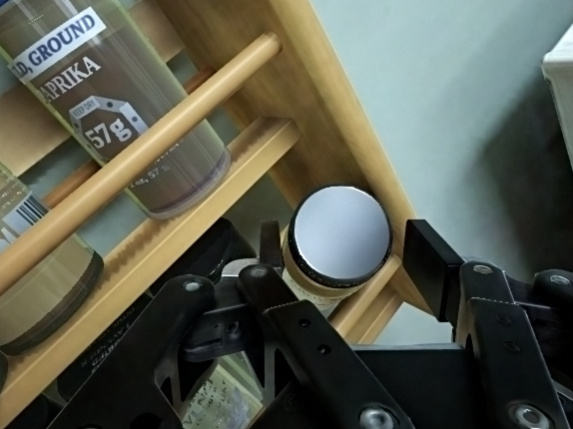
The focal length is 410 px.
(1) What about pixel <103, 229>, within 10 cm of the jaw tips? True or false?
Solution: false
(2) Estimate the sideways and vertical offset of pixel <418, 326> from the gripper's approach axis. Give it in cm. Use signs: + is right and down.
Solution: [11.0, 17.1]
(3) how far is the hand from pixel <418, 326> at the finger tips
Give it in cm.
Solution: 26.2
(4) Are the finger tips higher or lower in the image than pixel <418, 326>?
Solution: higher
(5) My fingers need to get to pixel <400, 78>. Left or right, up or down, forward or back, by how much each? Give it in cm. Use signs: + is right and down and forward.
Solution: [7.6, -5.0, 17.4]
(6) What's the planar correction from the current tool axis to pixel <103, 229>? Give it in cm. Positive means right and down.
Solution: [-11.5, 1.7]
